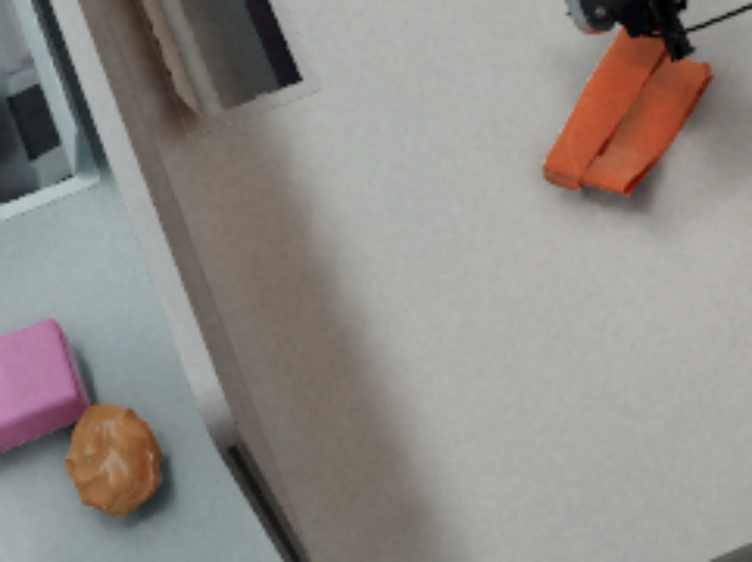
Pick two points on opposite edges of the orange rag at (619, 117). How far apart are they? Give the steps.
Physical span ≈ 8.3 cm
Edge pixels: (580, 94), (667, 146)
Span in the image = √((667 − 580)² + (146 − 94)²) = 101 px
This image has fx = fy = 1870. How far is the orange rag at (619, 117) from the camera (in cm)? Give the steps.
Depth = focal length × physical span ÷ span in the image = 1870 × 8.3 ÷ 101 = 153.7 cm
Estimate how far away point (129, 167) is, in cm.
116.2
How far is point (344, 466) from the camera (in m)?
1.43
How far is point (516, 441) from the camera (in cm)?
143.3
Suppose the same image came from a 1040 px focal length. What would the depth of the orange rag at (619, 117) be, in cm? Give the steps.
Depth = focal length × physical span ÷ span in the image = 1040 × 8.3 ÷ 101 = 85.5 cm
